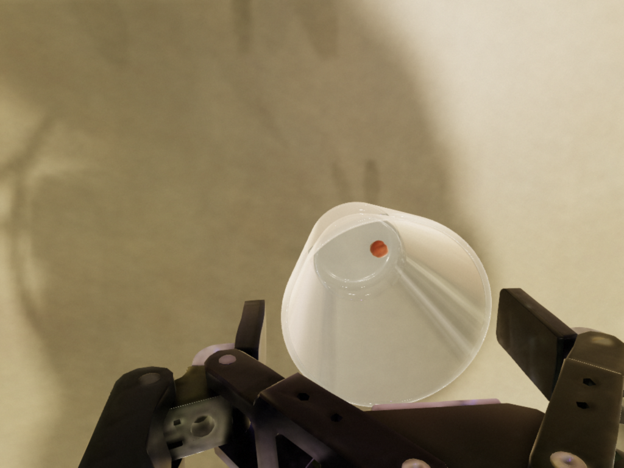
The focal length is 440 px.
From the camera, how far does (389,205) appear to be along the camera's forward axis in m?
0.231

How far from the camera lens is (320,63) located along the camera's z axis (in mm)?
210

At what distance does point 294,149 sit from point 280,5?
0.066 meters

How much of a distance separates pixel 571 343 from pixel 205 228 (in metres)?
0.171

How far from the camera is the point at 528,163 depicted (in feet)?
0.749

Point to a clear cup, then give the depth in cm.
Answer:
(359, 304), 22.0 cm

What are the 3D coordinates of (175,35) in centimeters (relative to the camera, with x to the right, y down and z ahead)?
(-6.4, -9.3, 20.3)

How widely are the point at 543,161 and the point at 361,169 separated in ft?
0.316

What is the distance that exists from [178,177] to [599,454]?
0.199 metres

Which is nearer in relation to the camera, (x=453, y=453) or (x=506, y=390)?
(x=453, y=453)

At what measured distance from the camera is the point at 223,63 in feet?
0.681

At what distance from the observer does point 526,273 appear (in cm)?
24.5

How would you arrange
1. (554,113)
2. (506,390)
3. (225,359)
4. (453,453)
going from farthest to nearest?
(506,390)
(554,113)
(225,359)
(453,453)

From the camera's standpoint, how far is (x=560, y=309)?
25.3cm

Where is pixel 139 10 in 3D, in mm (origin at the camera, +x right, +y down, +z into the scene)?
(-79, -102, 200)

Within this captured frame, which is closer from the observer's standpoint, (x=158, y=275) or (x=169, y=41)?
(x=169, y=41)

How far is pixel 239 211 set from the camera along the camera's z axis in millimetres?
228

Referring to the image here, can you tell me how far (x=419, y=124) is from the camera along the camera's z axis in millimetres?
220
